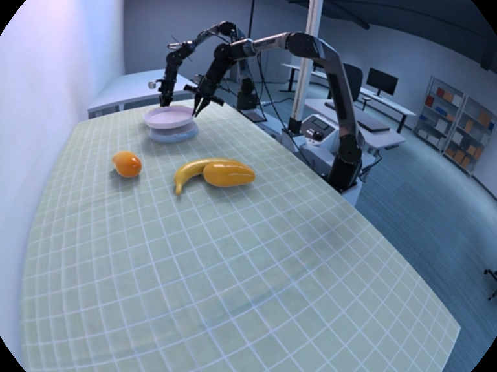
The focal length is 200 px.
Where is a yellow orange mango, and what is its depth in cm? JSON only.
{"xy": [218, 175], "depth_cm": 43.7}
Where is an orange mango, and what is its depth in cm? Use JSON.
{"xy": [133, 165], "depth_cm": 43.3}
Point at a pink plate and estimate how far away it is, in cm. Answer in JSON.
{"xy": [183, 116], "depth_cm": 65.4}
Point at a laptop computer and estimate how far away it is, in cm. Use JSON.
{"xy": [367, 119], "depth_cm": 86.2}
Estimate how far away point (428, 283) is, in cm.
98.1
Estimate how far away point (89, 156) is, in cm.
51.9
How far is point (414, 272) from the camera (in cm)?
31.5
